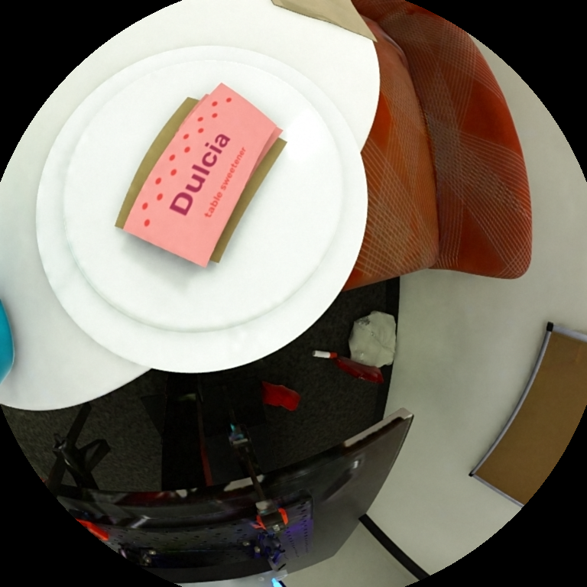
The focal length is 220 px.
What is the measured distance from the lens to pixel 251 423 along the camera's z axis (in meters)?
0.743

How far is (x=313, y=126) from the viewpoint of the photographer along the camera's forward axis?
0.084 metres

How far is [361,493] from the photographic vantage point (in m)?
0.232

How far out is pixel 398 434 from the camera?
0.699ft

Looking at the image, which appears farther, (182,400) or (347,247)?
(182,400)

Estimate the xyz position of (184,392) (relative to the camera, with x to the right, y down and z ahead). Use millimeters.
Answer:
(-249, 226, 415)

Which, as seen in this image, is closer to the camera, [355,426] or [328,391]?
[328,391]

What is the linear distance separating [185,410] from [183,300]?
0.404 metres

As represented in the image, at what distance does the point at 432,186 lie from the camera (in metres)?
0.547

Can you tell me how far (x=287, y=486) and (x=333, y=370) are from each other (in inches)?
39.72

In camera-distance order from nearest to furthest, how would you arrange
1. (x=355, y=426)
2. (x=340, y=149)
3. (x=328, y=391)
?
(x=340, y=149) < (x=328, y=391) < (x=355, y=426)

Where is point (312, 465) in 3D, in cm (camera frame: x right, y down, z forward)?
(1.9, 16.9, 16.5)

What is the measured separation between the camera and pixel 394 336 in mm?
1125

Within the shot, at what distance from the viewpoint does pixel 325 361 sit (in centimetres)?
106.6

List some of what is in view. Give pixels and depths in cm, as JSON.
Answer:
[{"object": "pink packet", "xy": [235, 131], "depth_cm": 5.8}, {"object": "red scrap", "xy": [276, 394], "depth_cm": 85.6}]

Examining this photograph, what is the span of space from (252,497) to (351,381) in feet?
3.867

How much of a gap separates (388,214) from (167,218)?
52.7 centimetres

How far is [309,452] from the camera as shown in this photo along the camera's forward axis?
120.8cm
